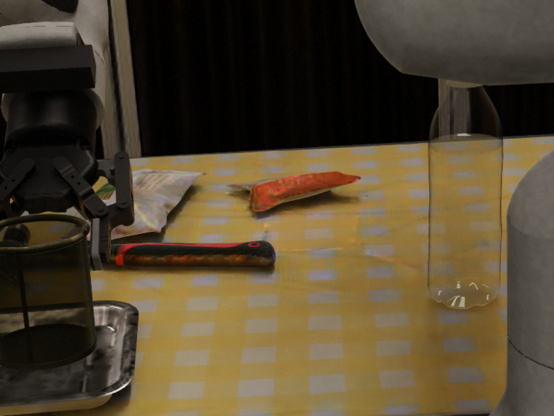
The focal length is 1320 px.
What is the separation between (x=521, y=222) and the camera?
65.4 cm

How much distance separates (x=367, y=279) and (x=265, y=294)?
9.4 cm

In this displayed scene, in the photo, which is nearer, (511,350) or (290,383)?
(511,350)

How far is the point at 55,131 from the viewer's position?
1082mm

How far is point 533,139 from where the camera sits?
157.9 centimetres

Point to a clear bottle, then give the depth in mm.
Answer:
(471, 167), 1056 mm

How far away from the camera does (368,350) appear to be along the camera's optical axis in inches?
41.31

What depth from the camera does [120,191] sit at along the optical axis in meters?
1.063

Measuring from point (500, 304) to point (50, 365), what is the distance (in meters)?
0.384

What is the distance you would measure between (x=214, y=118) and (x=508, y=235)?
1.268 meters

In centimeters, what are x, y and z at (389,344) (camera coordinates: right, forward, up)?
(9.0, 105.9, -10.9)

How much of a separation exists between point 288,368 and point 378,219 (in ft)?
1.144

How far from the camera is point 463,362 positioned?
102.0cm

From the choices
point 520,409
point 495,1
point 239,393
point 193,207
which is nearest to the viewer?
point 495,1

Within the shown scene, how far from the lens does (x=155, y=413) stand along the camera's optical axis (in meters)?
0.968

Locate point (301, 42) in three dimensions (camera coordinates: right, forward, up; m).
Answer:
(0.035, 1.879, 0.234)

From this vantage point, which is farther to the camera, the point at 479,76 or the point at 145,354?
the point at 145,354

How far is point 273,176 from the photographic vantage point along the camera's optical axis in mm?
1499
